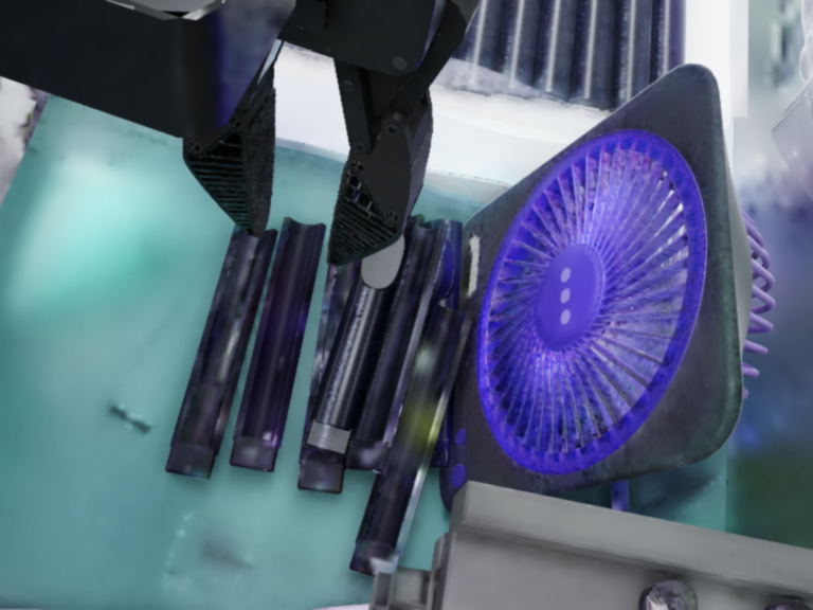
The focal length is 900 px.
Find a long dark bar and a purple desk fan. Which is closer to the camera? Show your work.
Long dark bar: pixel (283, 352), depth ≈ 43.6 cm
Purple desk fan: pixel (653, 275), depth ≈ 32.7 cm
Comparison: 32.7 < 43.6
Closer to the camera: purple desk fan
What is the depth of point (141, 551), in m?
0.397
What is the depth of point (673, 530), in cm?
21.8
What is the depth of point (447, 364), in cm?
42.7
